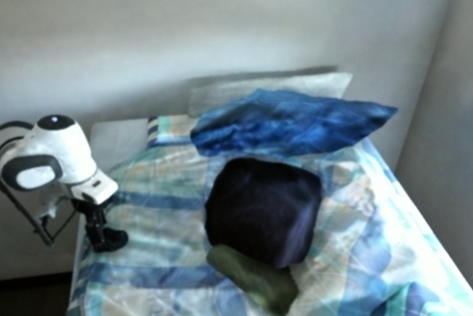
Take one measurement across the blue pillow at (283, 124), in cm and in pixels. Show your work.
Physical size ~ 62.5 cm
Opposite edges: (198, 121), (380, 128)
Size in the image = sqrt((380 - 198)**2 + (128 - 121)**2) = 182 px
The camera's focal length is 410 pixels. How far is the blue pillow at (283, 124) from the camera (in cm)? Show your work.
Distance = focal length * physical size / size in the image = 410 * 62.5 / 182 = 140.8 cm
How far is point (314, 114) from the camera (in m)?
1.391
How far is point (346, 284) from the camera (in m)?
0.917
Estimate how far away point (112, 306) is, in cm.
94.5
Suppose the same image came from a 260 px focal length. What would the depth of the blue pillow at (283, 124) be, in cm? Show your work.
Distance = focal length * physical size / size in the image = 260 * 62.5 / 182 = 89.3 cm
